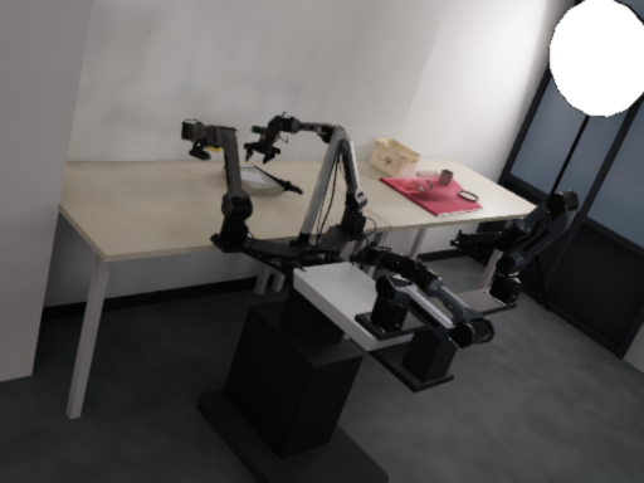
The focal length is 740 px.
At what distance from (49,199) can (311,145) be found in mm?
1500

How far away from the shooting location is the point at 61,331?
10.323ft

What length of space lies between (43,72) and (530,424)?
2.677 metres

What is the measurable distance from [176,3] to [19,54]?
0.793m

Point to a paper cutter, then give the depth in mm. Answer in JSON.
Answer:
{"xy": [257, 186], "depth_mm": 3117}

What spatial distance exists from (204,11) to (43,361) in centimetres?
152.8

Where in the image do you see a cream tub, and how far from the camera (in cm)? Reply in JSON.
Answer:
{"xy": [404, 159], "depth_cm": 383.1}

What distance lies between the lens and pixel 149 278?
3.447 meters

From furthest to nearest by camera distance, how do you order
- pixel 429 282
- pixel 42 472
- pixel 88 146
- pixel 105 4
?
pixel 88 146 → pixel 105 4 → pixel 42 472 → pixel 429 282

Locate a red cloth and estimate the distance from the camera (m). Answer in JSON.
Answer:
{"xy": [447, 203], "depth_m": 3.737}

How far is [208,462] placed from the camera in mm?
2722

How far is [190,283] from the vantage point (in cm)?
364.2

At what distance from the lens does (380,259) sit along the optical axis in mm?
2048

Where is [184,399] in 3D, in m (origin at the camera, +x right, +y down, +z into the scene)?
(-0.558, 0.639, 2.994)

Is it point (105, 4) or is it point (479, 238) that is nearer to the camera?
point (479, 238)

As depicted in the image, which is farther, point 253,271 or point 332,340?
point 253,271

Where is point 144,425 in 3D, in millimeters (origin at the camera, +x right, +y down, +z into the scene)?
(-672, 696, 2791)

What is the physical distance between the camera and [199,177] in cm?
311.1

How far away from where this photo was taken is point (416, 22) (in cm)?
374.3

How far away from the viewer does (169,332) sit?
3.371 metres
